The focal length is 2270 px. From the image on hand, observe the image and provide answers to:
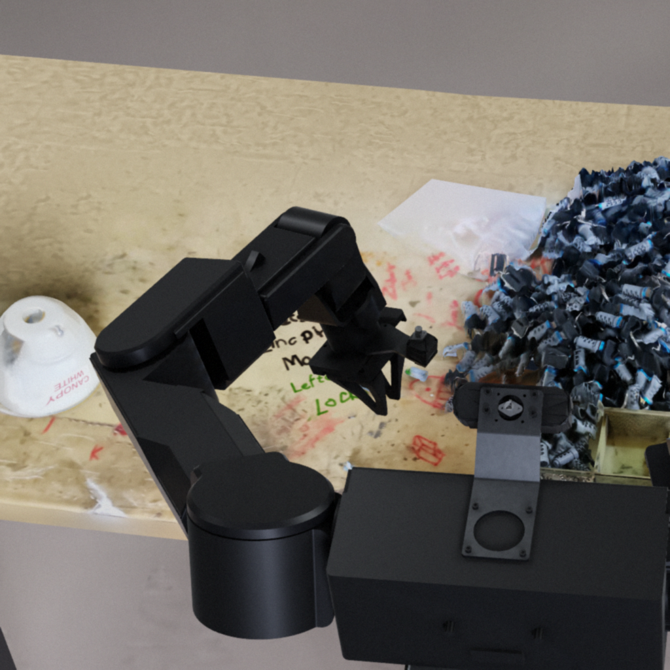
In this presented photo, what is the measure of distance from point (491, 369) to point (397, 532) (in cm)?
83.0

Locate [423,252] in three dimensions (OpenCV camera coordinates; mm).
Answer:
(107, -99, 2742)

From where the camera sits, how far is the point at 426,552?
1764 mm

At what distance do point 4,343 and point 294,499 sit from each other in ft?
2.799

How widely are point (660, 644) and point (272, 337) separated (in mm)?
616

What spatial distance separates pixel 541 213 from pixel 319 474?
965mm

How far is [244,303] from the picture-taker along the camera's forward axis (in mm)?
2198

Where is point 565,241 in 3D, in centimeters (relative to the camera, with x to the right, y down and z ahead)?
(27.4, -11.1, 269.4)

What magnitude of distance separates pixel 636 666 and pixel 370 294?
0.698 meters

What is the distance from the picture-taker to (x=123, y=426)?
214.7cm

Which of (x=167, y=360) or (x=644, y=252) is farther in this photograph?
(x=644, y=252)

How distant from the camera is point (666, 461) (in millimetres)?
2246

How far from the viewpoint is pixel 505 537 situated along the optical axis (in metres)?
1.766

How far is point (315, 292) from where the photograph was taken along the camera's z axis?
7.491 ft

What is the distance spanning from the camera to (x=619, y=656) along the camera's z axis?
1.775 metres

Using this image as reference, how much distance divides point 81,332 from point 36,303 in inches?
2.40

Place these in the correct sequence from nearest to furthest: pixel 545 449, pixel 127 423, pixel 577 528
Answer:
pixel 577 528
pixel 127 423
pixel 545 449

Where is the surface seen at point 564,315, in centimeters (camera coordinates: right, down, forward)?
(25.9, -2.3, 255.6)

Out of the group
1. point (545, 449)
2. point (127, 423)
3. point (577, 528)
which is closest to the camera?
point (577, 528)

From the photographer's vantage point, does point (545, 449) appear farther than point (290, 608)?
Yes

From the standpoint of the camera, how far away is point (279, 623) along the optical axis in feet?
5.957

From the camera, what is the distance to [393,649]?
5.976ft

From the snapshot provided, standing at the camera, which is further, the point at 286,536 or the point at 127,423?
the point at 127,423
